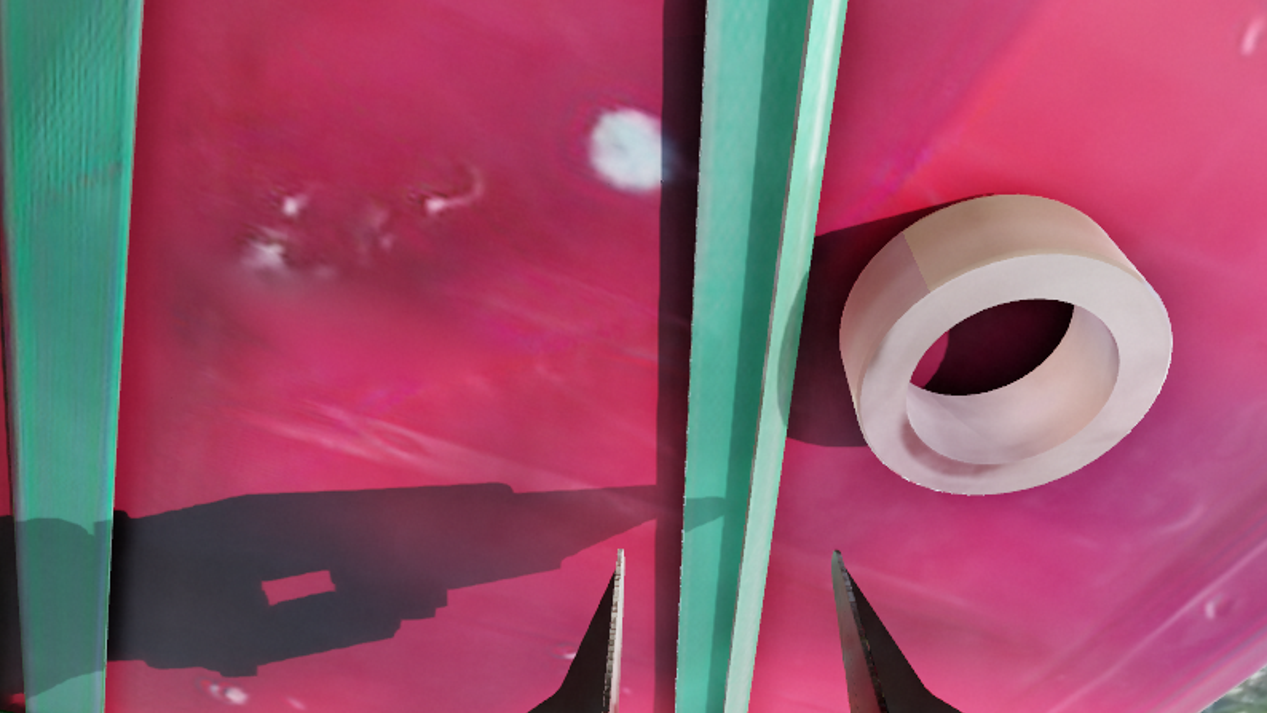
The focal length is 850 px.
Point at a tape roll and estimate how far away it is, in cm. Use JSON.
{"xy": [907, 295], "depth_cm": 11.0}
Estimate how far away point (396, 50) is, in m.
0.106
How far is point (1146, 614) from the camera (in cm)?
17.5
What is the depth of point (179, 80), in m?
0.108
